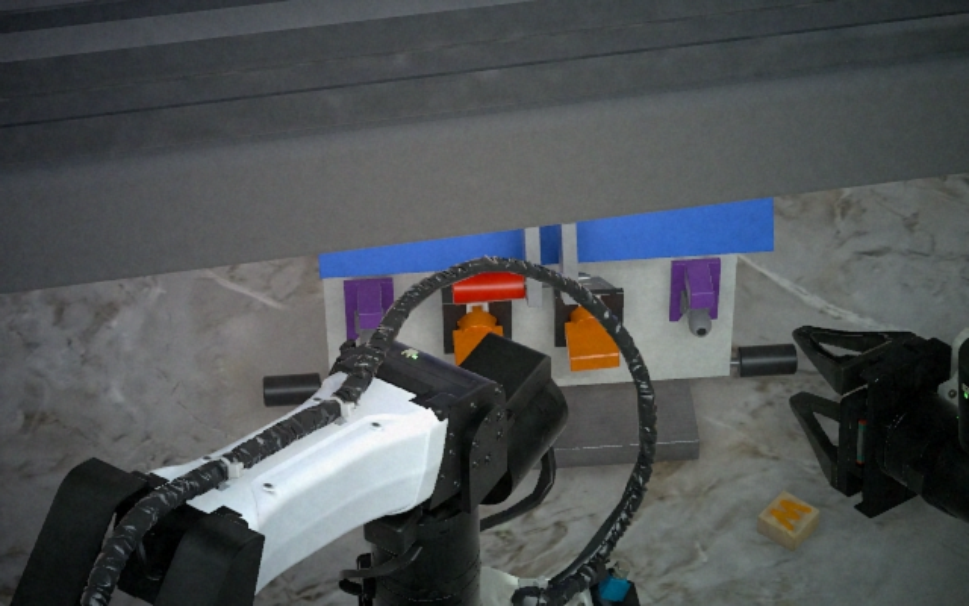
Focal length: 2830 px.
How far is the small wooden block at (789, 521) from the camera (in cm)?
179.6
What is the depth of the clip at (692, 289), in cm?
176.9
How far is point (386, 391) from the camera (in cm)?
135.0
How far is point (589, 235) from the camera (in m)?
1.558
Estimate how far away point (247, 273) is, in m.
1.979
